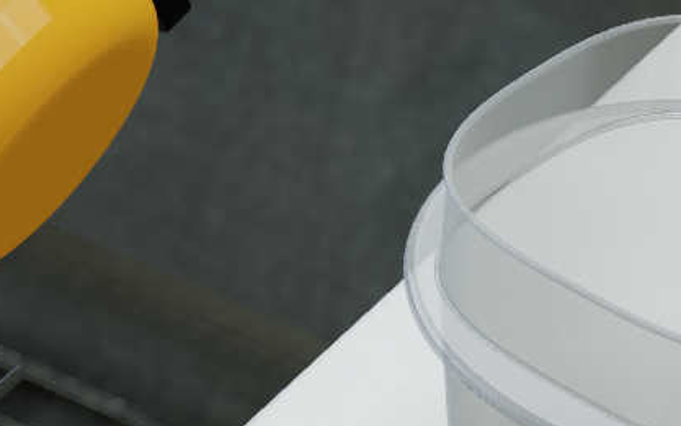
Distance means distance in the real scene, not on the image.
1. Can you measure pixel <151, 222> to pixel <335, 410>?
Roughly 34.6 cm.
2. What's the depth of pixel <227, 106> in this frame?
It's about 88.3 cm away.
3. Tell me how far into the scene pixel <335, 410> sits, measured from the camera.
56.5 cm.
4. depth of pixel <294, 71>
Maybe 87.0 cm.
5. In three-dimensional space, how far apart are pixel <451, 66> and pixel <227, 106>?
Roughly 5.7 cm.
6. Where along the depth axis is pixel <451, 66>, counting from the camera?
The camera is 84.9 cm from pixel <451, 66>.
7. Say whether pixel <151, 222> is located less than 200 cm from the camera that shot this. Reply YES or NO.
YES
